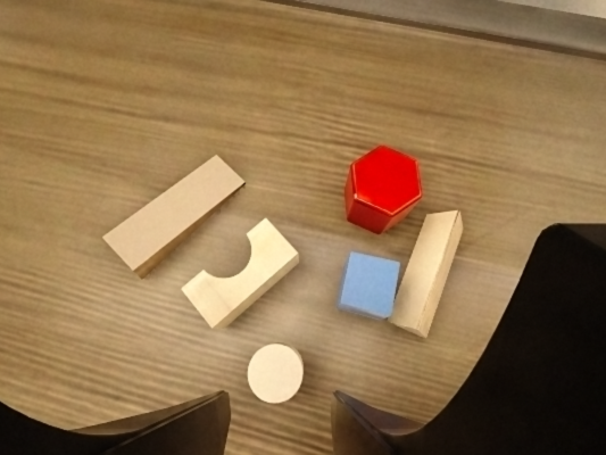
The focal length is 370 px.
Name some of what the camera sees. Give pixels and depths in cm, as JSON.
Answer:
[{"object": "wooden triangular prism", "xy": [407, 311], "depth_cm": 21.5}, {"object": "wooden block", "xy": [264, 241], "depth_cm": 21.0}, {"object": "wooden cylinder", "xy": [273, 364], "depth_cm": 19.1}, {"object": "blue cube", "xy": [364, 278], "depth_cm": 20.2}, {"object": "red hexagonal prism", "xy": [382, 178], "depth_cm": 20.8}]

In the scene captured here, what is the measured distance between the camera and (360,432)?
0.069 m

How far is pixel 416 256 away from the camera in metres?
0.232

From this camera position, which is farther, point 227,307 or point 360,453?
point 227,307

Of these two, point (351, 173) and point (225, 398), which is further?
point (351, 173)

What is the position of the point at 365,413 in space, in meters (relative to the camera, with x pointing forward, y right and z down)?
(0.077, 0.013, 0.038)

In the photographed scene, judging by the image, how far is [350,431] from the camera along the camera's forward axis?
8.0 cm

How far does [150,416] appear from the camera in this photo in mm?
73

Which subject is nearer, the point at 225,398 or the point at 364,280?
the point at 225,398

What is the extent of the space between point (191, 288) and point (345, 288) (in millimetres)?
84

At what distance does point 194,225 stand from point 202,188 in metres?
0.025

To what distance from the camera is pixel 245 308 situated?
22.3 cm

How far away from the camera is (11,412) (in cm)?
3.5

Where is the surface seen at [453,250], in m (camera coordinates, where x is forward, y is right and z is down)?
(0.230, 0.093, 0.015)

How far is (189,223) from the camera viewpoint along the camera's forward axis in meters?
0.231

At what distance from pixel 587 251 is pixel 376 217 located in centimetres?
19.8

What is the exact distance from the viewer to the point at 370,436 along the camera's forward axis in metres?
0.062
